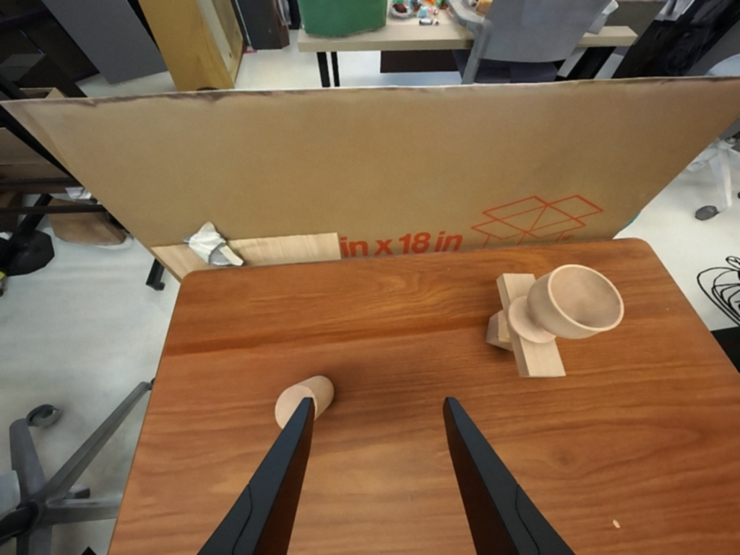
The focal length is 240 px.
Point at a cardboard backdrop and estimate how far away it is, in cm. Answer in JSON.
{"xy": [453, 152], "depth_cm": 22.6}
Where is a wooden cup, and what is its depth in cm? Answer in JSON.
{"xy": [571, 287], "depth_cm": 17.9}
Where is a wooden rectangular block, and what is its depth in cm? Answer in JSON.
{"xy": [535, 358], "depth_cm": 19.3}
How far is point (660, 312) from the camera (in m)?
0.273
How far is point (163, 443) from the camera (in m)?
0.219
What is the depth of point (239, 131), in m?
0.199
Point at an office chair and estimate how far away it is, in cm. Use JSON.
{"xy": [48, 512], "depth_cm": 63.5}
